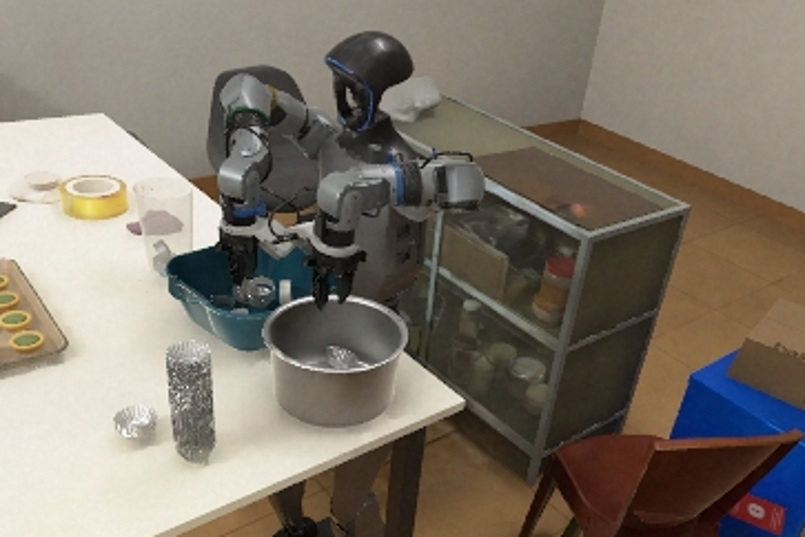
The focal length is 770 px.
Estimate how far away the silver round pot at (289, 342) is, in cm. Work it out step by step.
True span ≈ 18.5 cm
Edges: (270, 361), (398, 361)
Apparent span = 398 − 270 = 128 px
Distance = focal length × true span / apparent span = 770 × 18.5 / 128 = 111.3 cm
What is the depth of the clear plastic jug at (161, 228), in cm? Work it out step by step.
True span ≈ 8.8 cm
Edges: (141, 233), (192, 222)
Apparent span = √((192 − 141)² + (233 − 222)²) = 52 px
Distance = focal length × true span / apparent span = 770 × 8.8 / 52 = 130.3 cm
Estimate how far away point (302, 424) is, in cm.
115.4
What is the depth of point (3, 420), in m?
1.08
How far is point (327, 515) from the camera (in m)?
2.10
